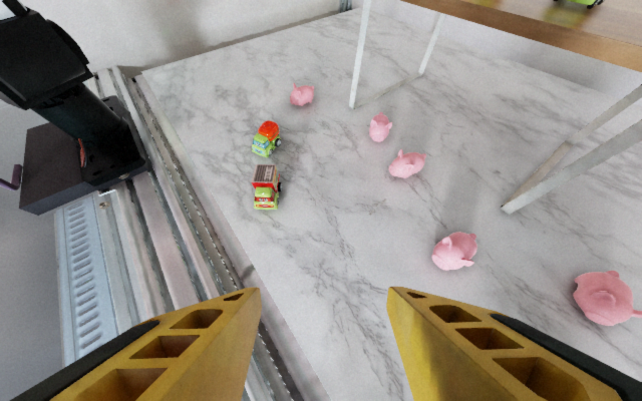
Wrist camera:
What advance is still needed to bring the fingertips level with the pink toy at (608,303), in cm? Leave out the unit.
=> 5.8
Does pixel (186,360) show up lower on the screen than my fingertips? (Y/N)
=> Y
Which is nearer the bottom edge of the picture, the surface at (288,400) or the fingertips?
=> the surface at (288,400)
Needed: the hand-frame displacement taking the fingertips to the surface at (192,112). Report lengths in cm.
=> 23.9 left / 11.8 up / 32.7 forward
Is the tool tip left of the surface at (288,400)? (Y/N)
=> N
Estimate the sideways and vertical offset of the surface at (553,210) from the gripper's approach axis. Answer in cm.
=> 30.0 right / 1.7 down
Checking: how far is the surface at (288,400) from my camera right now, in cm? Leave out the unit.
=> 16.9
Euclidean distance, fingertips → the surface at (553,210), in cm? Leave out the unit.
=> 33.7
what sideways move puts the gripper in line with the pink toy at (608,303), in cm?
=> 25.6 right
